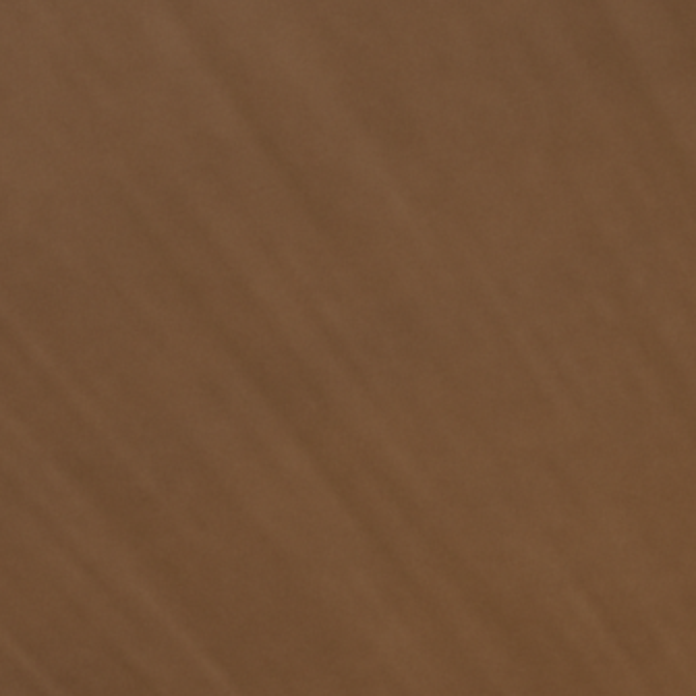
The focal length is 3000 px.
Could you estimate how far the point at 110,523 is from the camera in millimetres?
1001

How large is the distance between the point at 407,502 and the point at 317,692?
11.0 cm

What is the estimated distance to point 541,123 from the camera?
35.15 inches

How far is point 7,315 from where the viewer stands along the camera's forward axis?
0.92 metres

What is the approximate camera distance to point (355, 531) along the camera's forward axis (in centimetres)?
102.5

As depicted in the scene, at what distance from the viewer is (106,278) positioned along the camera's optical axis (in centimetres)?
91.2

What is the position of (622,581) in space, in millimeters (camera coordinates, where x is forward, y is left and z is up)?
(1072, -98, -83)

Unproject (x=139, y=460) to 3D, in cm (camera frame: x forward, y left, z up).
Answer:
(97.9, 6.8, -3.7)

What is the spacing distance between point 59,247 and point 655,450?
0.771 feet

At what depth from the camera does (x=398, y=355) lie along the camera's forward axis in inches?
37.82

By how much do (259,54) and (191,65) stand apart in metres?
0.02

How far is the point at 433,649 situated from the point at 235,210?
247 mm

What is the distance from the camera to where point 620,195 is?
0.92 meters

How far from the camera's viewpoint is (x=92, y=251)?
90.2 cm

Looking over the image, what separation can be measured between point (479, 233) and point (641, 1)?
0.10 metres

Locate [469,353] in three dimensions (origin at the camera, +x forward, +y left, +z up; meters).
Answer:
(0.966, -0.039, -0.002)

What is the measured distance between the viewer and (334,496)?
3.311 feet
